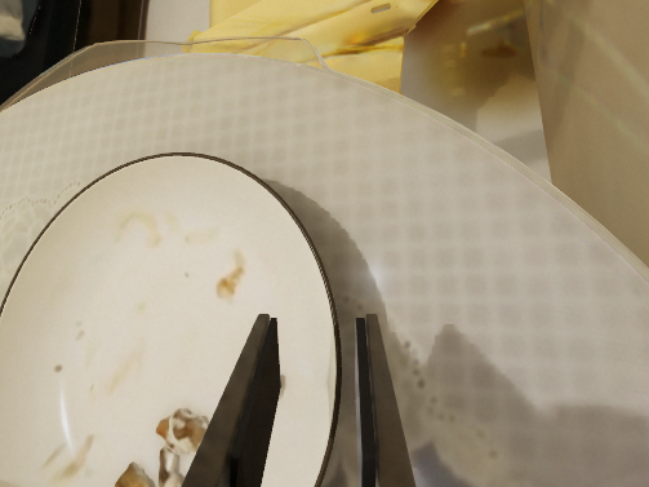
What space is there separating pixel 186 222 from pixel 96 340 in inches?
3.36

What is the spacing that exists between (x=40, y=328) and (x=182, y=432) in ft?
0.367

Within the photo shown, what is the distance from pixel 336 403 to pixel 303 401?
0.034m

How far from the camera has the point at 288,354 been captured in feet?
0.648

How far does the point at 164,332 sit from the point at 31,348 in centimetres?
8.3

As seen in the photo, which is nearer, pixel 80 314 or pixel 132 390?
pixel 132 390

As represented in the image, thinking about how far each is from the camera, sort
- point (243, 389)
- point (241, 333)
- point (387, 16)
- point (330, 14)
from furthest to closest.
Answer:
point (387, 16), point (330, 14), point (241, 333), point (243, 389)

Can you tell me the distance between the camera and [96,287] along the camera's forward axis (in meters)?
0.250

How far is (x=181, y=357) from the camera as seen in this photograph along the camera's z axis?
0.723 feet

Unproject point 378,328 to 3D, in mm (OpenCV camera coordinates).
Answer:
(17, 26, 129)

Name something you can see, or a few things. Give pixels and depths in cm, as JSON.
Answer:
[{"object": "food scrap", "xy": [173, 433], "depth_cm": 20.8}]

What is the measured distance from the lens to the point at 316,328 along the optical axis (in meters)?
0.186

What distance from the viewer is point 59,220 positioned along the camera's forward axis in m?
0.237

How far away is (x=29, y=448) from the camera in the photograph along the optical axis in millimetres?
232

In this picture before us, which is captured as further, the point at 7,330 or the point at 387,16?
the point at 387,16

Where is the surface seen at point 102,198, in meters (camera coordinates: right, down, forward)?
(-0.126, -0.027, 0.235)

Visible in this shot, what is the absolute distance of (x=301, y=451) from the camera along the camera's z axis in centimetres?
18.0

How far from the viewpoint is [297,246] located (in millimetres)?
189
